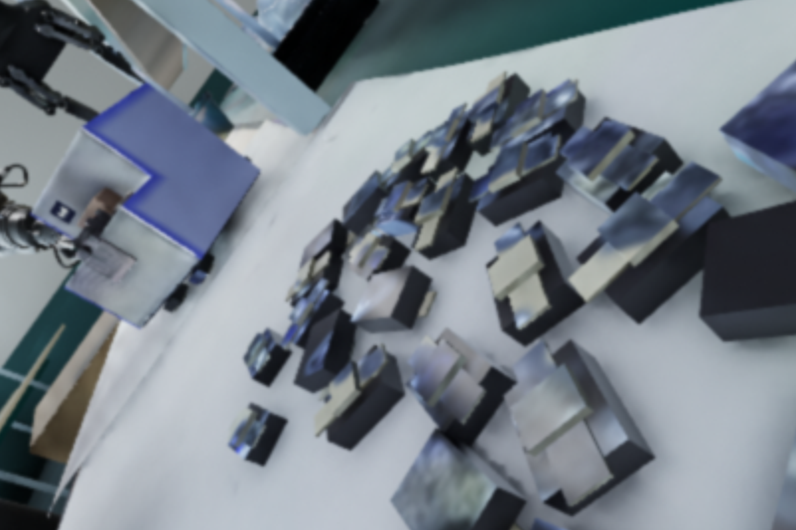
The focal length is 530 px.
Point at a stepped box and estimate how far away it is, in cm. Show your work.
Location: (122, 179)
Endpoints: (68, 289), (197, 121)
Apparent span = sqrt((197 - 68)**2 + (289 - 121)**2) = 212 px
True span ~ 21.0 cm
Depth = focal length * true span / apparent span = 530 * 21.0 / 212 = 52.5 cm
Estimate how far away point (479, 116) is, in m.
0.196
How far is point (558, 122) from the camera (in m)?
0.156
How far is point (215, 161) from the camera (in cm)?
55.2
